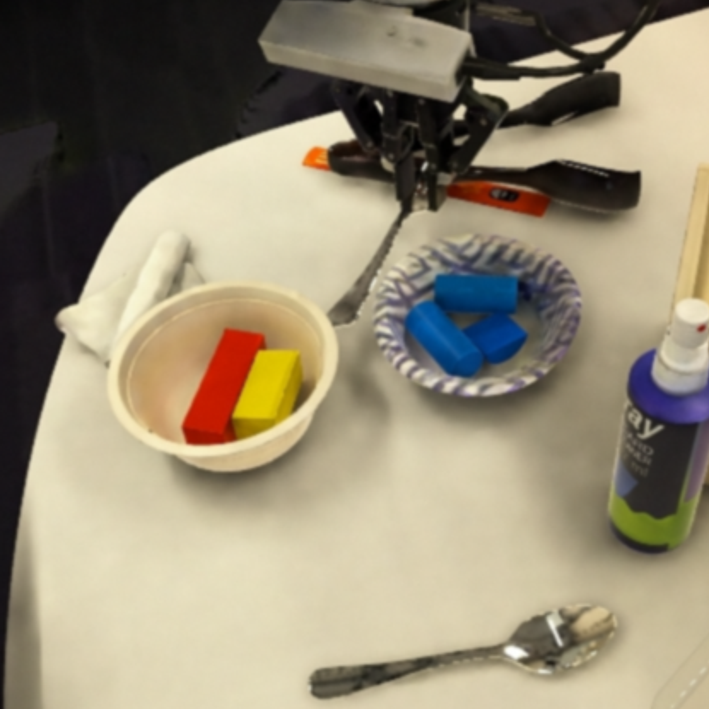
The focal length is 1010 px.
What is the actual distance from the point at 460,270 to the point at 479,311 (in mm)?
43

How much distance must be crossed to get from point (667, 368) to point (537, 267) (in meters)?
0.24

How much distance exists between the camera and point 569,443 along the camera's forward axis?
669 millimetres

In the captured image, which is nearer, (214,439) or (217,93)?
(214,439)

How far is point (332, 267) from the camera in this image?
0.81 metres

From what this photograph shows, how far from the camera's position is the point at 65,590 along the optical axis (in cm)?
63.6

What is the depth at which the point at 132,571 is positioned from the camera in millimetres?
640

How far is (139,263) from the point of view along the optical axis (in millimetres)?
836

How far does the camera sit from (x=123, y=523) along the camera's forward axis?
665 millimetres

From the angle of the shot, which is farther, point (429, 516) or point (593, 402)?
point (593, 402)

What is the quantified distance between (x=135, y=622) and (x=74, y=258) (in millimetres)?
1493

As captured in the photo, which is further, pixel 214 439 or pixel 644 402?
pixel 214 439

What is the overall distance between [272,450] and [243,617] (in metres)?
0.11

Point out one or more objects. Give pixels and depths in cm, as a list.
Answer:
- purple spray bottle (648, 450): 53.3 cm
- blue cylinder (465, 354): 69.0 cm
- fork (356, 299): 73.6 cm
- red block (231, 352): 70.1 cm

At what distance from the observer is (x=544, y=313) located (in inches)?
28.82

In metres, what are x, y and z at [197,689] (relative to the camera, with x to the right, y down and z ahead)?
(-0.092, 0.195, 0.582)

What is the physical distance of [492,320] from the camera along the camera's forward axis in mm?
724

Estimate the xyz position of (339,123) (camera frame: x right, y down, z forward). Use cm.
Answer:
(-1.4, -21.3, 93.5)
